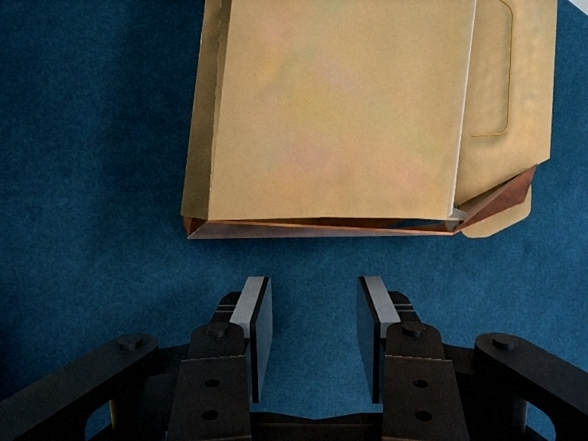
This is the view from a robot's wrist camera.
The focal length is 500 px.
> What planar move lines the claw up with the point at 541,19, no forward motion? No need to be exact. Tell me briefly.
Approximately 9 cm to the right and 9 cm up.
> The point at 524,288, left of the hand or right of it? Tell me briefly.
Hmm, right.
> How far do the fingertips need to slide left or right to match up with the point at 528,198? No need to be exact. Tell me briefly.
Maybe 8 cm to the right.
> find the forward offset of the point at 528,198 from the fingertips along the gripper's axis
No need to be exact. Tell me briefly.
Still 5 cm.
> In the wrist camera image, does the gripper need to move up or down to point straight at the point at 528,198? Tell me briefly.
Head up to aim at the point at 528,198.
> Robot, how far forward along the approach axis is the point at 524,288 from your fingertips? No need to be exact. Tell me briefly.
It's 8 cm.
> What is the forward (approach-axis) distance from the jaw tips to the point at 541,19? No need to be exact. Tell me briefly.
Around 7 cm forward.
